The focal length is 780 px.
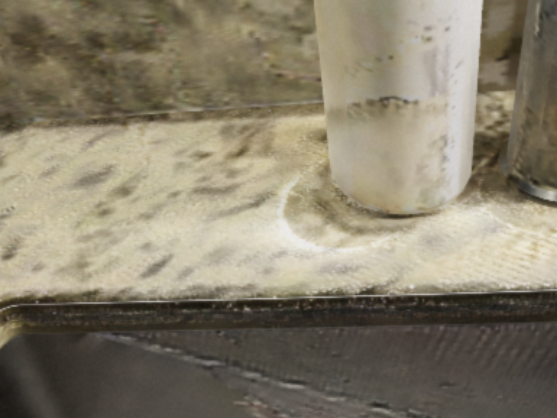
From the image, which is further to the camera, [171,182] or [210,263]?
[171,182]

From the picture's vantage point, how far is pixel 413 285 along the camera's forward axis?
1.066 ft

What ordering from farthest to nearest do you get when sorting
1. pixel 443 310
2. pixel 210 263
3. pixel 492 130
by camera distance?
pixel 492 130, pixel 210 263, pixel 443 310

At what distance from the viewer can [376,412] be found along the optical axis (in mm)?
380

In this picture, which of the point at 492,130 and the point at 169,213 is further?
the point at 492,130

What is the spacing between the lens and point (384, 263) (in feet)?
1.100

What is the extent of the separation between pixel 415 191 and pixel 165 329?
0.125m

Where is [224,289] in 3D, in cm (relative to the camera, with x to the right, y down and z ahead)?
(-2.3, 3.5, 33.2)

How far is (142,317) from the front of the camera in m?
0.334

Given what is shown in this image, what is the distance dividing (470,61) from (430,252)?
3.23 inches

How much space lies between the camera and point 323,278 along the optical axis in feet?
1.090

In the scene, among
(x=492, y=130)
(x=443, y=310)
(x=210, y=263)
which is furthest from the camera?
(x=492, y=130)

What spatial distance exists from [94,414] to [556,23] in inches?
11.03

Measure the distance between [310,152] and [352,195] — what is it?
47 mm

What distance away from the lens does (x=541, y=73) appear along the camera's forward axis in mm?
319

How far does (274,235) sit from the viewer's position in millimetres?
354

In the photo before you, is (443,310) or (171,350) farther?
(171,350)

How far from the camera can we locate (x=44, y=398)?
383 millimetres

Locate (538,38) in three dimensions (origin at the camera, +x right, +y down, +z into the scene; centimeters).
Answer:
(10.2, -6.7, 31.2)

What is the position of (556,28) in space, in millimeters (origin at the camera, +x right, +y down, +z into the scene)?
(106, -69, 302)

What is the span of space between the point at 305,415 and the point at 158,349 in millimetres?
84

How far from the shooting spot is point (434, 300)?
1.052ft

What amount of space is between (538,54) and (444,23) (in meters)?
0.051
